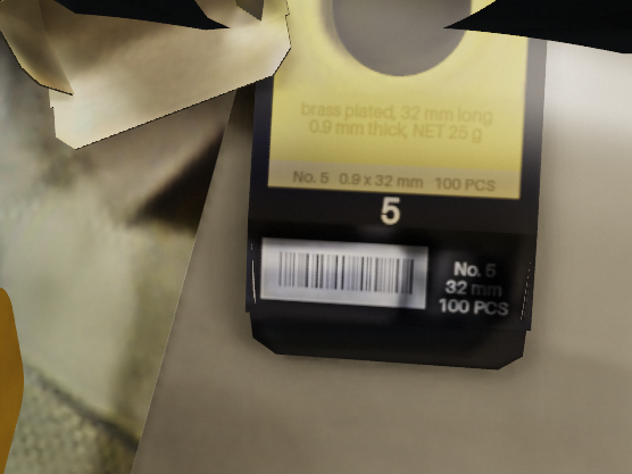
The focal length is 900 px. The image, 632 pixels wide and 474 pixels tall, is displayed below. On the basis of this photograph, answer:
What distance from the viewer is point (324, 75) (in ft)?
0.516

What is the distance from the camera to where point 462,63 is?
6.07 inches

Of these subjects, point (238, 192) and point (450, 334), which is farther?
point (238, 192)

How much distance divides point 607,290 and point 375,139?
0.174 feet

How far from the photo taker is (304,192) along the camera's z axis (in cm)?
15.8

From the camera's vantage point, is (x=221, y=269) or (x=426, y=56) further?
(x=221, y=269)

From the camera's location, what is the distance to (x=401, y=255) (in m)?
0.156

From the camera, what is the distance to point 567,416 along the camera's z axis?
16.9 cm

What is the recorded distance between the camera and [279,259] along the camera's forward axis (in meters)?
0.159

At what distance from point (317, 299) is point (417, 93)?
40 millimetres

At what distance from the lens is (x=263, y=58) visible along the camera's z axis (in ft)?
0.507

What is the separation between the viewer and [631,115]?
0.168 meters

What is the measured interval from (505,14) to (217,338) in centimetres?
16.4

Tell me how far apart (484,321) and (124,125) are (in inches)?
2.86

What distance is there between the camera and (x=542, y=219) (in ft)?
0.557

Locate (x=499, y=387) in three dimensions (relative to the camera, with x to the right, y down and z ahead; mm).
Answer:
(35, 28, 171)

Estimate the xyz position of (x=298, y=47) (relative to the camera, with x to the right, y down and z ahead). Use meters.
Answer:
(-0.003, -0.033, 0.158)

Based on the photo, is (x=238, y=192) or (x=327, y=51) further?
(x=238, y=192)

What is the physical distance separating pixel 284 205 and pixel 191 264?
1.19 inches

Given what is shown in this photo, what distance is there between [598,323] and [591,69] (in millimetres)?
48

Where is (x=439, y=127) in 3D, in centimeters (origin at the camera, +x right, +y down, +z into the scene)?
(2.1, -1.9, 15.5)
